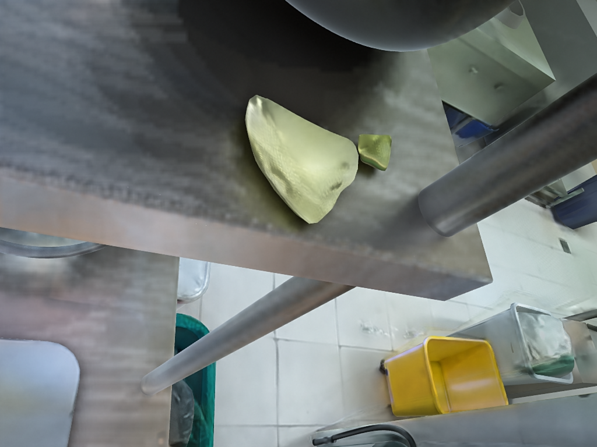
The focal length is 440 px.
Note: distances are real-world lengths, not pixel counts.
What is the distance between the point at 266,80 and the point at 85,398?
0.470 metres

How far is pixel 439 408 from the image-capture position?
1.481 meters

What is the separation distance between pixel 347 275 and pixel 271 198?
0.055 m

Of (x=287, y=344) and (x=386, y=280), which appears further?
(x=287, y=344)

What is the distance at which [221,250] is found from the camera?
0.152m

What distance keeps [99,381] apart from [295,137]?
48.0cm

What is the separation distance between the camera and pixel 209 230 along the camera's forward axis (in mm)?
138

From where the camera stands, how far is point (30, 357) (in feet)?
1.512

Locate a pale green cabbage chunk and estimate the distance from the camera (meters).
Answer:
(311, 189), 0.143 meters

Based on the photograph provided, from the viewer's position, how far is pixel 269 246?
5.98 inches

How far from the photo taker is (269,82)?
0.175 metres

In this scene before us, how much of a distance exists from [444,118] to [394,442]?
3.636 feet

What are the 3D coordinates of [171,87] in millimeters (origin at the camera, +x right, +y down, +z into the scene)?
(-42, -46, 145)

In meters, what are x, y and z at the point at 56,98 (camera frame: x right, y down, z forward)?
(-0.067, -0.035, 0.120)

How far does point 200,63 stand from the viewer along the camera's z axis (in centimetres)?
15.7

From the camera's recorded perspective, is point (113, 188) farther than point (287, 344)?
No

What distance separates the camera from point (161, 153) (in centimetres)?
13.1
